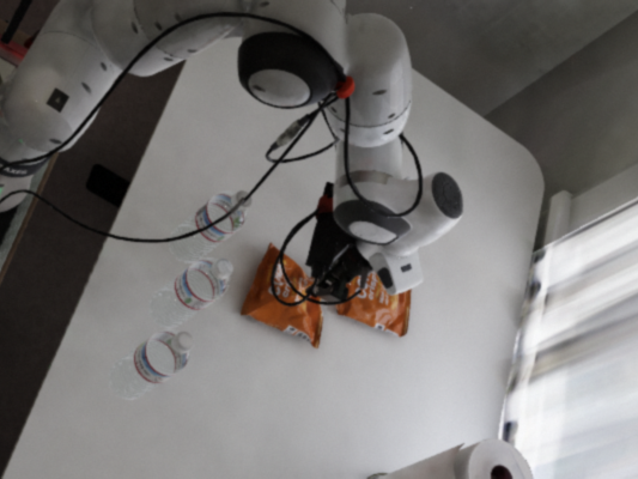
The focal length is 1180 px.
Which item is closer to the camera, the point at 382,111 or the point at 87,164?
the point at 382,111

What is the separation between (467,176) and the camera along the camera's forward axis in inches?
92.41

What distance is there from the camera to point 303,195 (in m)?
2.094

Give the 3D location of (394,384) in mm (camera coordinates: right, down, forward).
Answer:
(130, 251, 2047)

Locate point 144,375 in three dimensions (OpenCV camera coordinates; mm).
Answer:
(-246, 191, 1664)

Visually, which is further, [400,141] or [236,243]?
[236,243]

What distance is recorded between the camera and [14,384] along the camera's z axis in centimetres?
246.1

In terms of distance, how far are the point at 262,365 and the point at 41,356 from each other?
2.581 feet

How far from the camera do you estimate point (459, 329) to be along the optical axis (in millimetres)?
2180

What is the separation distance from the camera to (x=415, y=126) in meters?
2.320

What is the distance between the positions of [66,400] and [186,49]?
61.2 cm

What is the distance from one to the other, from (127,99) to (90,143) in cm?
17.1

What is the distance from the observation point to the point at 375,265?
5.745 ft

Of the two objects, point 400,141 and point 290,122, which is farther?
point 290,122

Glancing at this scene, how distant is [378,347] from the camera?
81.07 inches

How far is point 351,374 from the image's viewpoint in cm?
200.5

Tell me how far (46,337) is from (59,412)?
2.878ft

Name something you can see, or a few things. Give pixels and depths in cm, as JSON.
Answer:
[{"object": "water bottle", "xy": [127, 373], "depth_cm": 169.2}]
